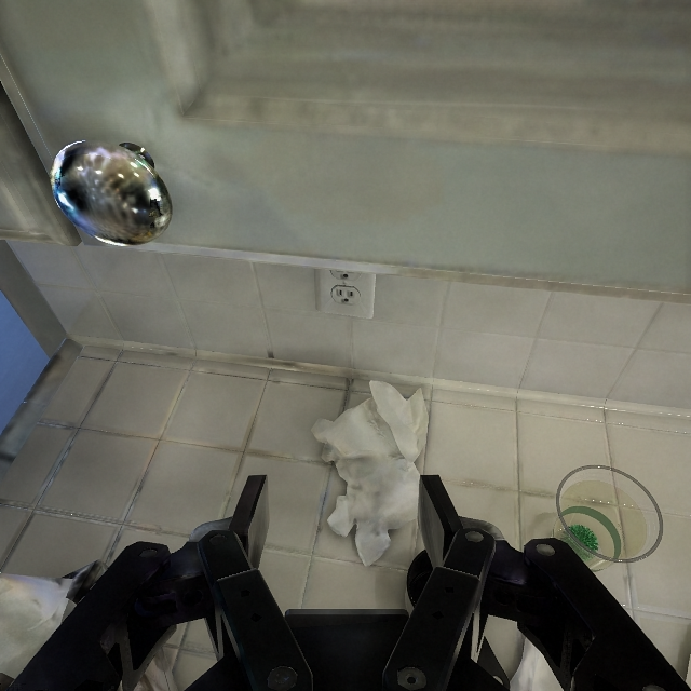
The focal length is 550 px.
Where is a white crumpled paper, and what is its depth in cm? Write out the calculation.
Pixel: (368, 442)
Opposite edges: (356, 542), (374, 381)
Size in pixels = sqrt((374 - 356)^2 + (542 - 381)^2) = 162 px
Physical size ≈ 18.9 cm
Distance = focal length * physical size / size in pixels = 550 * 18.9 / 162 = 64.2 cm
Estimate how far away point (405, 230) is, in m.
0.170
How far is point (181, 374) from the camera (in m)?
0.771
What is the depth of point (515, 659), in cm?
53.6
